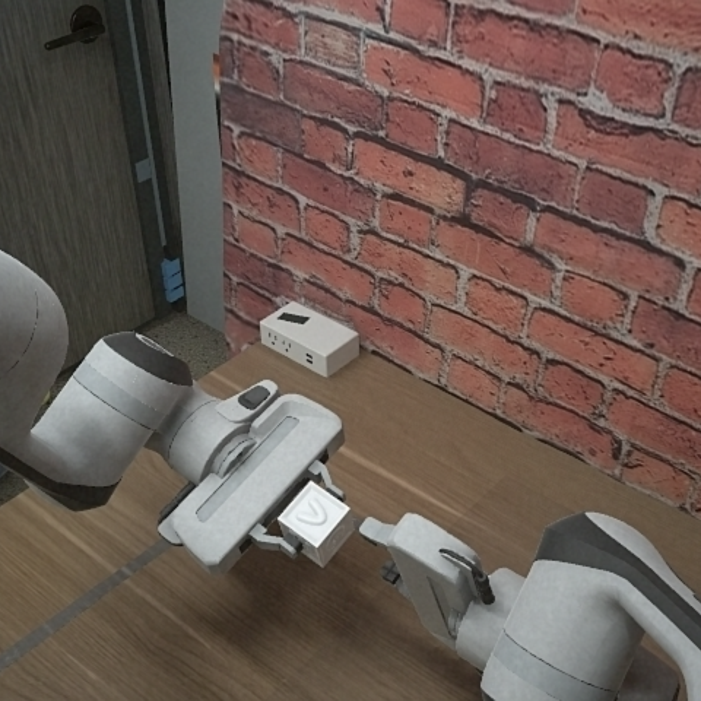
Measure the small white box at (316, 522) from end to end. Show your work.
Real size ≈ 5.3 cm
Edge pixels: (301, 541), (337, 498)
Size in the image = √((337 - 301)² + (541 - 498)²) = 56 px
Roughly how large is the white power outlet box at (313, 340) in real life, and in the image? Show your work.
Real size ≈ 14.7 cm
Edge pixels: (268, 316), (351, 360)
Size in the image = √((351 - 268)² + (360 - 316)²) = 94 px
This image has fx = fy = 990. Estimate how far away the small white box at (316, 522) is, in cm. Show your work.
Distance from the camera = focal length · real size / size in the image = 990 · 5.3 / 56 = 93.7 cm
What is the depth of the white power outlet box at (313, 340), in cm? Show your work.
Distance from the camera = focal length · real size / size in the image = 990 · 14.7 / 94 = 154.8 cm
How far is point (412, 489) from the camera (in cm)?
128.7
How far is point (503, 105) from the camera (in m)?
1.16
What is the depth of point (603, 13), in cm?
103.5
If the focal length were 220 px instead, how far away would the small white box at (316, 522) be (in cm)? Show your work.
Distance from the camera = focal length · real size / size in the image = 220 · 5.3 / 56 = 20.8 cm
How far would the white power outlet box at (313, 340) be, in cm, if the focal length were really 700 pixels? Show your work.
Distance from the camera = focal length · real size / size in the image = 700 · 14.7 / 94 = 109.5 cm
